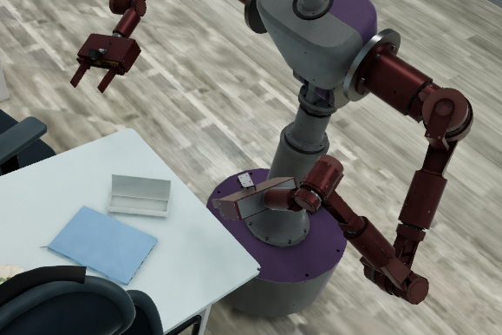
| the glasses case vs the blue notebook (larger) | the blue notebook |
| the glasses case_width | 0.3 feet |
